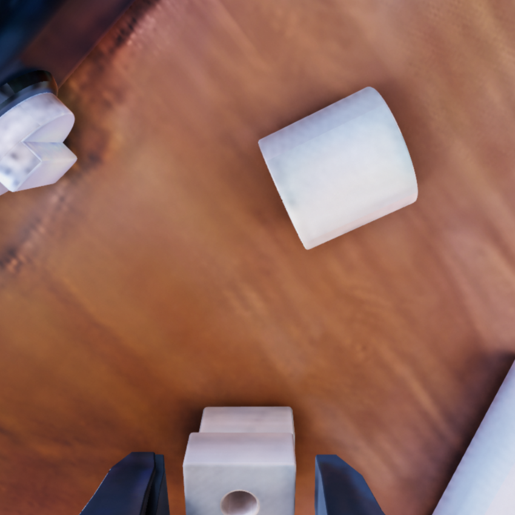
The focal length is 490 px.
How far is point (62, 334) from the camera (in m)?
0.155
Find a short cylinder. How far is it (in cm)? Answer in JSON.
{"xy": [365, 172], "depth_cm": 10.9}
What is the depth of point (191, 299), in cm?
15.1
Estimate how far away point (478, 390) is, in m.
0.162
